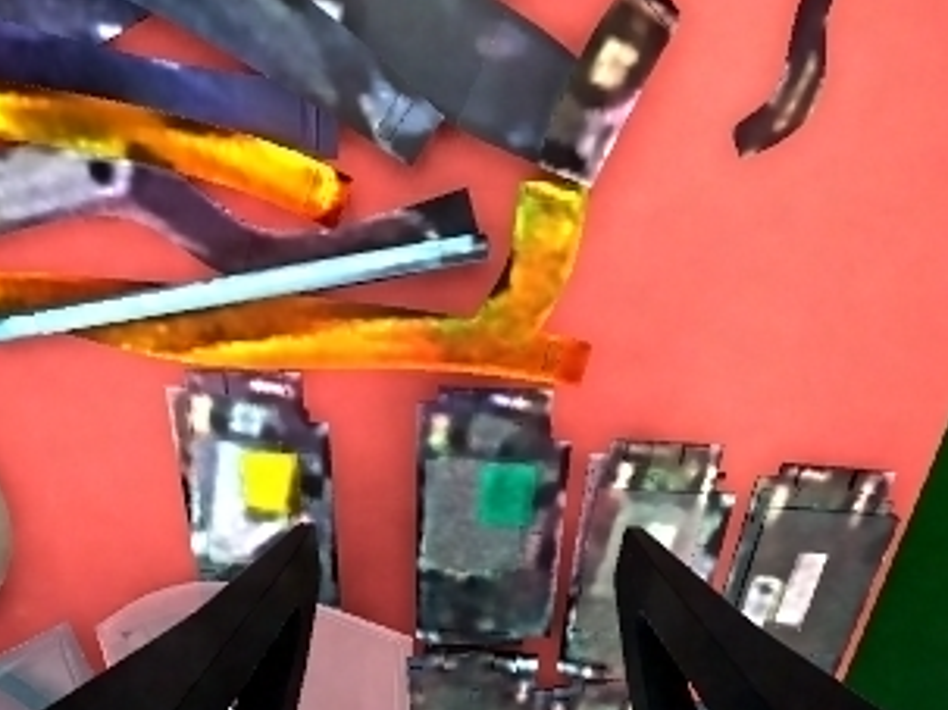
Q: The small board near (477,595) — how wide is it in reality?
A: 46 millimetres
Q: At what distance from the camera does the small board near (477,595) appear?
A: 205 millimetres
